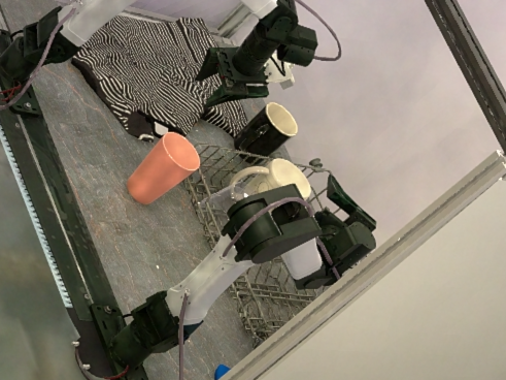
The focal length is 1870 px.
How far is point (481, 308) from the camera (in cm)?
271.8
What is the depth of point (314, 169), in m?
3.848
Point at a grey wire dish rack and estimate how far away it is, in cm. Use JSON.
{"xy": [256, 326], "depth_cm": 351.4}
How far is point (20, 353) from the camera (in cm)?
301.6
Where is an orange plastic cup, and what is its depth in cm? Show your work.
Position in the image: (156, 179)
Edges: (128, 190), (191, 143)
Span in the image = sqrt((191 - 128)^2 + (190 - 143)^2) = 79 px
Real span: about 14.7 cm
Distance from the camera = focal length * real span / span in the image = 1870 * 14.7 / 79 = 348.0 cm
